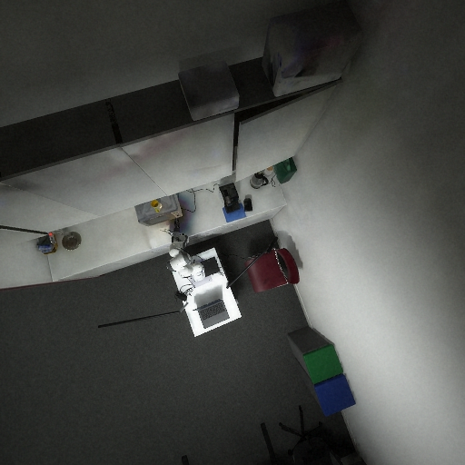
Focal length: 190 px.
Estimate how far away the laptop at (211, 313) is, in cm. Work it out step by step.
Real size ~ 32.5 cm
Opposite edges: (200, 318), (226, 307)
Size in pixels = sqrt((226 - 200)**2 + (318 - 307)**2) = 28 px
Depth = focal length * real size / size in pixels = 190 * 32.5 / 28 = 220.5 cm
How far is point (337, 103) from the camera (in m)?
1.106
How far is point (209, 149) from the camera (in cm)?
119.1
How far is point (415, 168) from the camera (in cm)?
81.9
